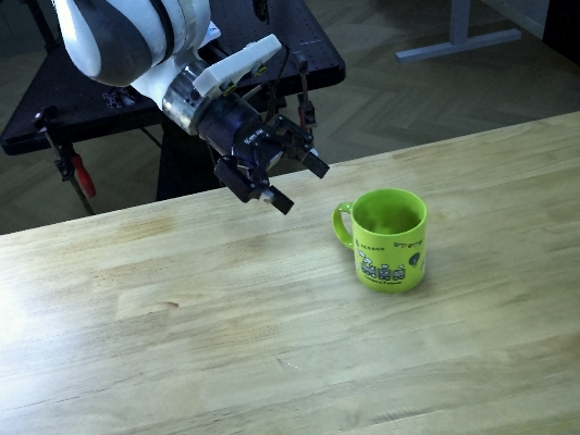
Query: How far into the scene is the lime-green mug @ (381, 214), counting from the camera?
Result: I'd say 61.8 centimeters.
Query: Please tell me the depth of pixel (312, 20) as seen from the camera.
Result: 117.7 centimeters or so.
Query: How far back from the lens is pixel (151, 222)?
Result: Somewhere near 76.9 centimeters.
